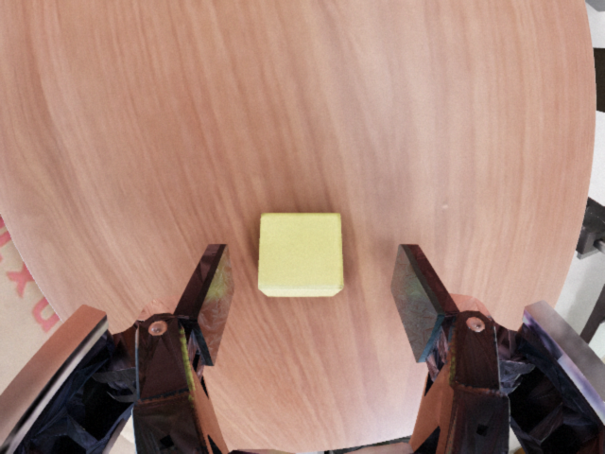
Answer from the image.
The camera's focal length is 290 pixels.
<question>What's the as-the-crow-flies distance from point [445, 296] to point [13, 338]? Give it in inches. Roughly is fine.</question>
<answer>about 10 inches</answer>
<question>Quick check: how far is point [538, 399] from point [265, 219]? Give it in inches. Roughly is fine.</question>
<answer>about 4 inches</answer>
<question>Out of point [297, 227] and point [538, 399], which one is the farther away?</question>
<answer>point [297, 227]</answer>
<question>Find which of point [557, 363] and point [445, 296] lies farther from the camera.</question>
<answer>point [445, 296]</answer>
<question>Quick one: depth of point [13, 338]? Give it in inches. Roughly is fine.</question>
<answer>about 4 inches</answer>
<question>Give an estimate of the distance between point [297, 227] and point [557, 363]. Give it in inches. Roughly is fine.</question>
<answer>about 4 inches</answer>
